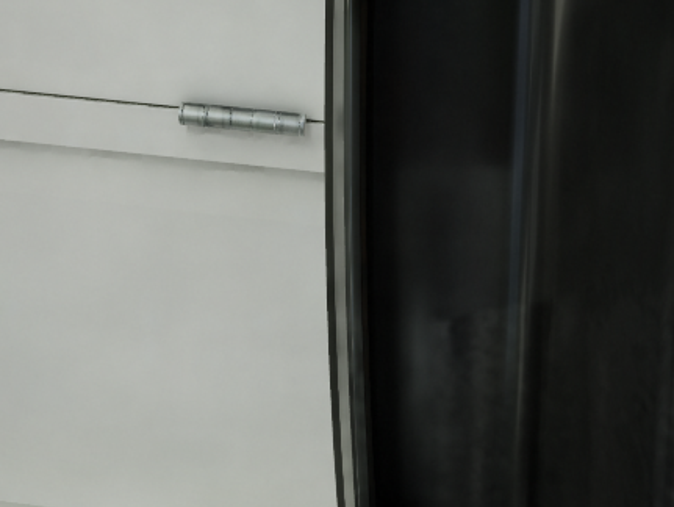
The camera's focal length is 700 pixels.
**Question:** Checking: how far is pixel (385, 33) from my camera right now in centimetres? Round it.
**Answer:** Around 12 centimetres.

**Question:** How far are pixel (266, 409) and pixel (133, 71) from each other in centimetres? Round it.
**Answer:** Around 43 centimetres.

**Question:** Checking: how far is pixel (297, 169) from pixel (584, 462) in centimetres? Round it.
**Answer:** Around 62 centimetres.

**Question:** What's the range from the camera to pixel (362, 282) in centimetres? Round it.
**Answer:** Around 11 centimetres.

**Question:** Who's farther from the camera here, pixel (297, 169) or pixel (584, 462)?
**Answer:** Pixel (297, 169).

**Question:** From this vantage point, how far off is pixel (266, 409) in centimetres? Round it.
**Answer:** Around 87 centimetres.

